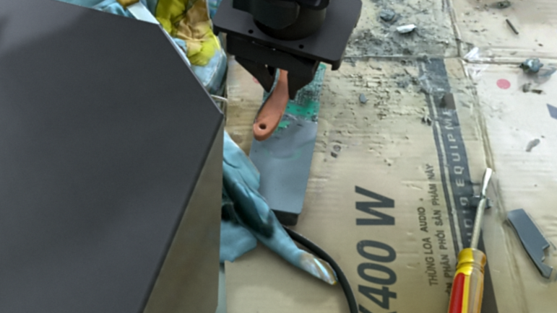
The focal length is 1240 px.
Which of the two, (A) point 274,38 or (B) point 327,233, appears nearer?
(A) point 274,38

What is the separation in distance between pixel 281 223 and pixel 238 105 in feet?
0.442

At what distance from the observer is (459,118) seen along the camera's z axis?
1.085 metres

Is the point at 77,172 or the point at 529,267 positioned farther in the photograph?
the point at 529,267

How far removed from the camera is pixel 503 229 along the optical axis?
3.307 ft

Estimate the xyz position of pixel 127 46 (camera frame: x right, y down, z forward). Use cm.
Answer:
(-9.5, -6.9, 78.0)

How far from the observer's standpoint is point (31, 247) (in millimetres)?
676

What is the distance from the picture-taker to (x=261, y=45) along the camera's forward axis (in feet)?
3.067

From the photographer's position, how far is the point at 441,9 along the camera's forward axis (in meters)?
1.174

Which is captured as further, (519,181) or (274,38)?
(519,181)

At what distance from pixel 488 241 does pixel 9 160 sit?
43.7 centimetres

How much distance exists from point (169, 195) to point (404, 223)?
34.5 cm

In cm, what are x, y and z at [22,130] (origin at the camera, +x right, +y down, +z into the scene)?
(-15.0, -1.5, 73.0)

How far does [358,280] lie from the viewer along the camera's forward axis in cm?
96.7

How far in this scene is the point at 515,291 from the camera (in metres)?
0.969

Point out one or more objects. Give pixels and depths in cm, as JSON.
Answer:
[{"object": "blue-grey scrap", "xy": [525, 230], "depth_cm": 100.4}, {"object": "orange handled paint brush", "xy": [266, 117], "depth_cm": 100.0}, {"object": "black cable", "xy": [342, 278], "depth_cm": 96.0}]

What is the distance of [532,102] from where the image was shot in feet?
3.620

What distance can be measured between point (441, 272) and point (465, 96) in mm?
196
